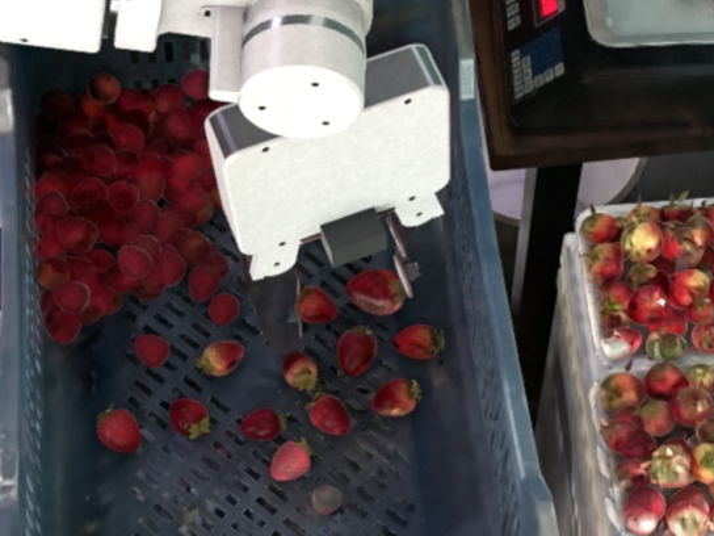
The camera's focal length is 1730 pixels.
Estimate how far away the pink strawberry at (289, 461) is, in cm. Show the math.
Actual span ≈ 3.8 cm
Edges: (271, 475), (309, 446)
Span in the image = √((309 − 271)² + (475 − 446)²) = 48 px
Depth = focal length × actual span ÷ span in the image = 1730 × 3.8 ÷ 48 = 137.0 cm
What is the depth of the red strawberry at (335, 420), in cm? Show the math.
Actual span ≈ 3.9 cm
Edges: (313, 398), (347, 432)
Span in the image = √((347 − 313)² + (432 − 398)²) = 48 px
Depth = focal length × actual span ÷ span in the image = 1730 × 3.9 ÷ 48 = 140.6 cm
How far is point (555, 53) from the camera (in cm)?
169.3
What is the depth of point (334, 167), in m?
1.136
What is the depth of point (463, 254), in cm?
148.1
